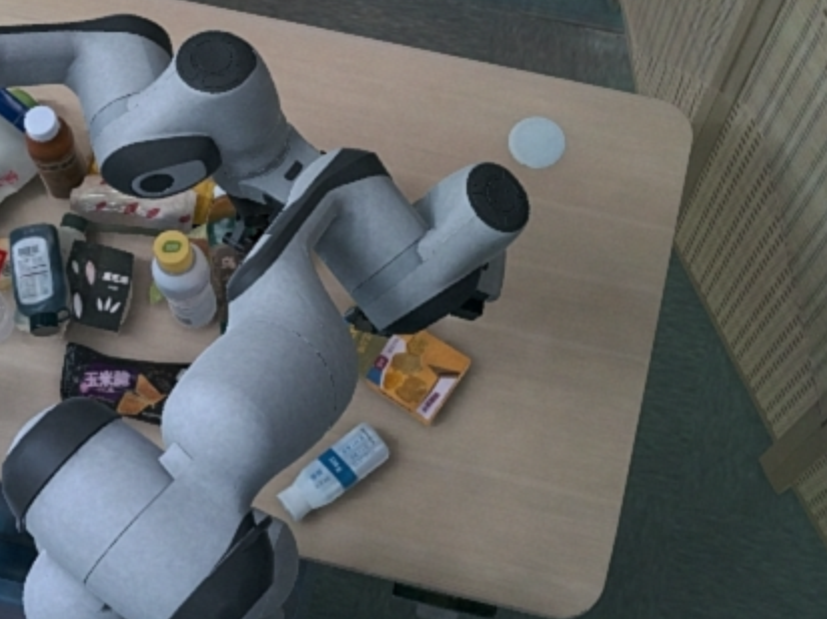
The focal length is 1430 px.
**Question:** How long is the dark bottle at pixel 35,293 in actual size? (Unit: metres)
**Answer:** about 0.11 meters

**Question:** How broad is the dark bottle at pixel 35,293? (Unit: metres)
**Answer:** about 0.06 meters

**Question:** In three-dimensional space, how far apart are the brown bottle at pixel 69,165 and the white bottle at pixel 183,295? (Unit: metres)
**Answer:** about 0.24 meters

